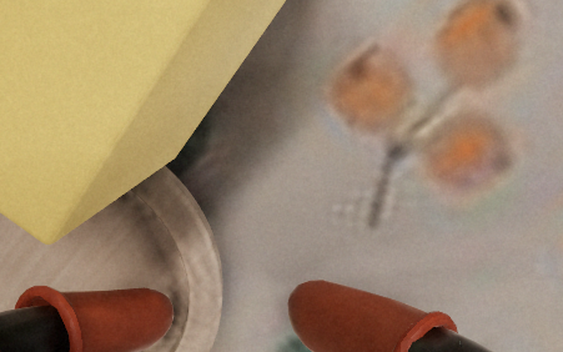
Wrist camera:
Operator: how far away is the spot at pixel (95, 293) from the spot at pixel (151, 20)
Options: 12 cm | 7 cm | 4 cm | 20 cm
Robot: 7 cm
Operator: is the spot at pixel (151, 20) behind the spot at pixel (281, 92) depth-wise
Options: No | Yes
Robot: No
Operator: Please report the distance between the lens and the spot at pixel (95, 293).
Options: 28 cm | 8 cm | 15 cm
Robot: 8 cm
Operator: What distance separates the spot at pixel (65, 350) from the camera?
Options: 4 cm | 7 cm | 3 cm | 11 cm
Robot: 7 cm
Operator: quick q: the spot at pixel (116, 76) under 7.2 cm from the cam?
Options: Yes | No
Robot: Yes
Operator: How far does the spot at pixel (207, 127) lie from the point of view of this shot?
Options: 11 cm | 24 cm
Robot: 11 cm
